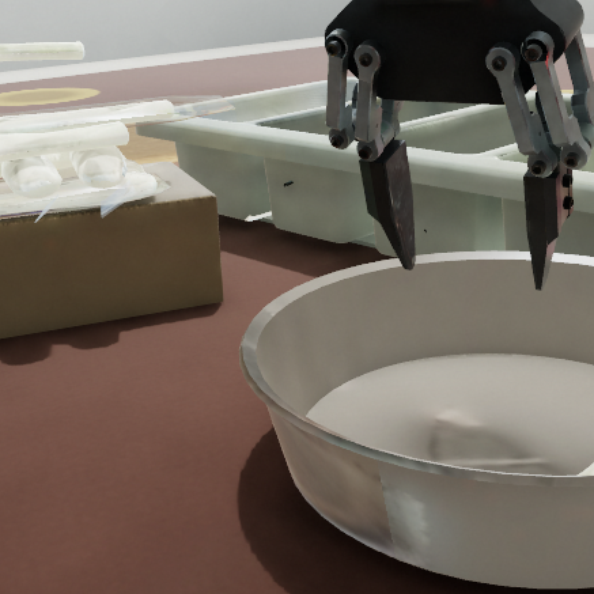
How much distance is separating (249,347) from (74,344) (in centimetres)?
20.8

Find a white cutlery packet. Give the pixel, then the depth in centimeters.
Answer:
[18, 144], 59.1 centimeters

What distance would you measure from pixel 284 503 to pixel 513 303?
0.200 meters

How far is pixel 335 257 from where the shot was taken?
75.5 centimetres

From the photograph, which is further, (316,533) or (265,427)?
(265,427)

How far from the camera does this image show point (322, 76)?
1.828 metres

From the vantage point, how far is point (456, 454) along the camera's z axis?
0.448 metres

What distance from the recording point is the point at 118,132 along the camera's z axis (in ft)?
2.015

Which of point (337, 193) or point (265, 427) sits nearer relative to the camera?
point (265, 427)

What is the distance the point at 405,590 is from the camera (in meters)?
0.363

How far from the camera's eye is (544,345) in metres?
0.544

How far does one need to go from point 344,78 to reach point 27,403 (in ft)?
0.895

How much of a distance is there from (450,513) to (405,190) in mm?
141

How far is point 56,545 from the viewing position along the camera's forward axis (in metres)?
0.399

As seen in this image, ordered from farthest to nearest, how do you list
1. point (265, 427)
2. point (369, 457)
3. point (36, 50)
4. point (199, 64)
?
point (199, 64)
point (36, 50)
point (265, 427)
point (369, 457)

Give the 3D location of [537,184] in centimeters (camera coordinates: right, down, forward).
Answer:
(9.1, -4.3, 36.0)

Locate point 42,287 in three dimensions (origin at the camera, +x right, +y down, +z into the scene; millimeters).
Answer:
(-166, -6, 618)

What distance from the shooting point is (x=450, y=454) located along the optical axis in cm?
44.8
